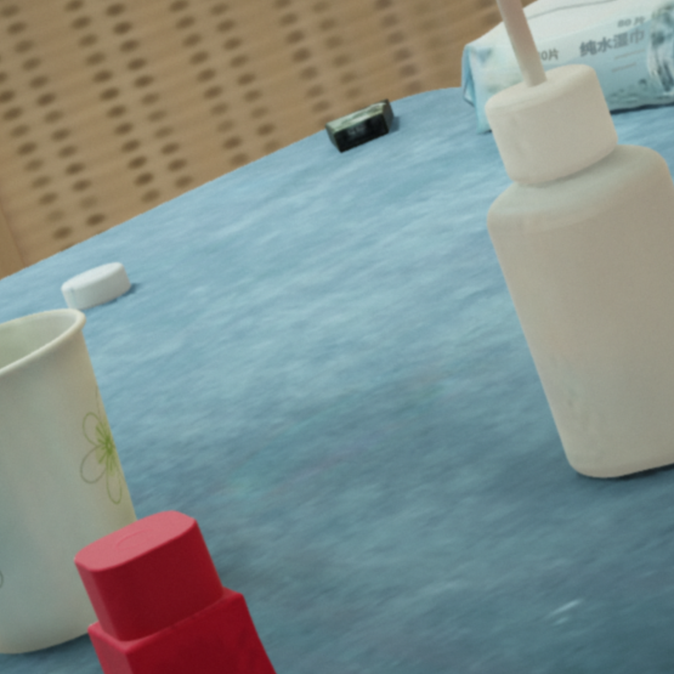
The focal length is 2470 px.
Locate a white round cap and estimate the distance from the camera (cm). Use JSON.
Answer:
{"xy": [80, 299], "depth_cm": 119.6}

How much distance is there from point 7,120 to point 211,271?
459mm

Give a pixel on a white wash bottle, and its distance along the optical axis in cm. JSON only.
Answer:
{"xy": [624, 340], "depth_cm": 66.8}

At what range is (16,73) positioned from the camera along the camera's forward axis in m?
1.591

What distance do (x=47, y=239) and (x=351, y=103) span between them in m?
0.218

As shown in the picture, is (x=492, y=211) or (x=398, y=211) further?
(x=398, y=211)

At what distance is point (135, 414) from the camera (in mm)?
959

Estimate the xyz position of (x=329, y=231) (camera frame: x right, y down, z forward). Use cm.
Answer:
(-0.3, -5.0, 116.7)

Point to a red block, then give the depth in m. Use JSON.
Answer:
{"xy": [191, 669], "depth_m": 0.582}

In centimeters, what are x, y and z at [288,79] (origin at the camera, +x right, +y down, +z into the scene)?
(-3.2, -16.9, 161.8)

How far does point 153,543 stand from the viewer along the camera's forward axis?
582 mm

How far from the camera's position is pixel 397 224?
1.126 m

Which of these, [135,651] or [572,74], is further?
[572,74]

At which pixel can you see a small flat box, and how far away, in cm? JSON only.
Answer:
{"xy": [363, 126], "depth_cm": 136.6}

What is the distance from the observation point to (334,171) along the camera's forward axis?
4.321 ft

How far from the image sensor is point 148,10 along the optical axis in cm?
159.6

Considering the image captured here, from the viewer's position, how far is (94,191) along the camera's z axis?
1.613 metres

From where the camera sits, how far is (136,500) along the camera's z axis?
0.841 metres

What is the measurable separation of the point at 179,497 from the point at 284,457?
1.49 inches

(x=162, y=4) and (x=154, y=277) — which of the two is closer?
(x=154, y=277)

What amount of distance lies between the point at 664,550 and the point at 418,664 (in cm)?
6.9
